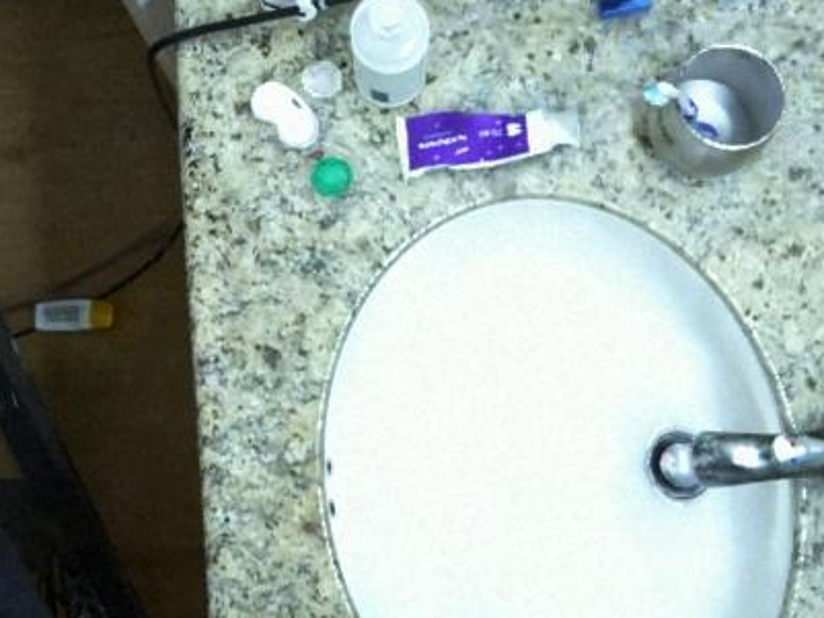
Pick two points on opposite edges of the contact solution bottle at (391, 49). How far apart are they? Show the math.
True size ≈ 5.5 cm
Opposite edges: (351, 49), (427, 49)
Size in the image = 427 - 351 = 76 px
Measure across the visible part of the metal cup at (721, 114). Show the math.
True size ≈ 8.3 cm
Opposite edges: (670, 76), (765, 147)
Size in the image = √((765 - 670)² + (147 - 76)²) = 119 px
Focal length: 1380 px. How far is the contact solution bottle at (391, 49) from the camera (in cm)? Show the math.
Depth = focal length · true size / size in the image = 1380 · 5.5 / 76 = 99.9 cm
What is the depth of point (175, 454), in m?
1.885
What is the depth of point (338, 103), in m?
1.130
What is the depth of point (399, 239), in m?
1.097
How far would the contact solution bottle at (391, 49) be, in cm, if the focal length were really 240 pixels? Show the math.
Depth = focal length · true size / size in the image = 240 · 5.5 / 76 = 17.4 cm
